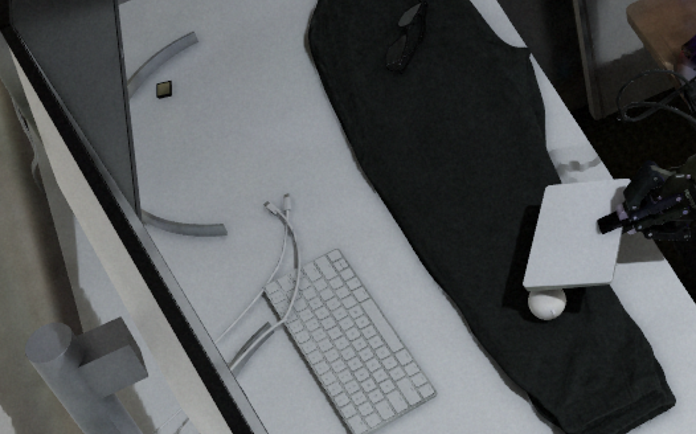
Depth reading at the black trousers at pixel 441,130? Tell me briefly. It's roughly 1.99m from the lens.
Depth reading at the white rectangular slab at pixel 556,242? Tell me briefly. It's roughly 1.74m from the lens.
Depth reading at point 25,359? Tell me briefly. It's roughly 1.67m from the lens.
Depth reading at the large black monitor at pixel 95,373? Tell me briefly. It's roughly 1.42m from the lens.
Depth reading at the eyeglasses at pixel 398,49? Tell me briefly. It's roughly 2.09m from the lens.
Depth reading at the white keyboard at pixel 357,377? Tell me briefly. It's roughly 1.78m from the lens.
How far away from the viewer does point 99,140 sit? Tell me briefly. About 1.71m from the camera.
